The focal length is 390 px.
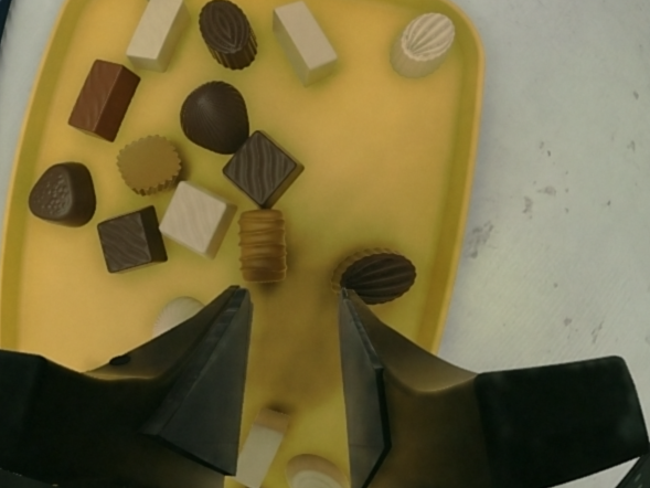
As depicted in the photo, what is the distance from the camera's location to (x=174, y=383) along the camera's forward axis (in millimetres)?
70

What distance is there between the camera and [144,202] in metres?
0.170

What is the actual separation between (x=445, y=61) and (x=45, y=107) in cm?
20.6

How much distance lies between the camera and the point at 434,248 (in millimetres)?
177

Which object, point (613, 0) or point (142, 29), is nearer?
point (142, 29)

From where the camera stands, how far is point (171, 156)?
0.158 meters

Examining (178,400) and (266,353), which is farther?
(266,353)

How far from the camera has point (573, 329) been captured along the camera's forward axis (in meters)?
0.188

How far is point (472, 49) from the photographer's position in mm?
167

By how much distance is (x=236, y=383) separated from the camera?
115mm

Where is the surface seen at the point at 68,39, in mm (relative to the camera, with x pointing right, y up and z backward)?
(-136, 112, -161)

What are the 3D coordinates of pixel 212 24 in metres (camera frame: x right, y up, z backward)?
(-0.048, 0.097, -0.150)

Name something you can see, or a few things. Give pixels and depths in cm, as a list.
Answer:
- white rectangular chocolate [307, 48]: 15.2 cm
- dark rounded triangular chocolate [65, 195]: 15.0 cm
- white oval chocolate [322, 486]: 16.6 cm
- light brown chocolate [267, 253]: 15.7 cm
- dark square chocolate [277, 171]: 15.8 cm

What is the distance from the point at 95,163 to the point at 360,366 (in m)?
0.157

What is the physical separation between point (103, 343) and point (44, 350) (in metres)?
0.040

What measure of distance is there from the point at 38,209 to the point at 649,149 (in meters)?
0.347

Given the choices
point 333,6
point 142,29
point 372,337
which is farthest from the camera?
point 333,6

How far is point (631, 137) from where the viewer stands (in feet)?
0.616
